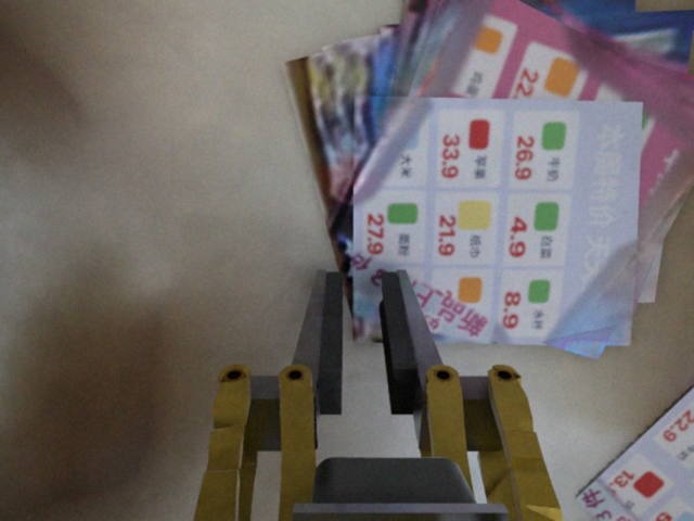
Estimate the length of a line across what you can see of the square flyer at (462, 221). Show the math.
True size ≈ 13.7 cm
Edges: (353, 219), (637, 225)
Size in the image = √((637 - 353)² + (225 - 219)²) = 284 px
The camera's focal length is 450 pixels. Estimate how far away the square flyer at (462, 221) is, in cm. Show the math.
Depth = focal length × true size / size in the image = 450 × 13.7 / 284 = 21.7 cm
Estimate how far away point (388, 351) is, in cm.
17.7
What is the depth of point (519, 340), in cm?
22.9
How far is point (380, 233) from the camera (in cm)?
21.6
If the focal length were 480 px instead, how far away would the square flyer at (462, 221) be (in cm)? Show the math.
Depth = focal length × true size / size in the image = 480 × 13.7 / 284 = 23.2 cm
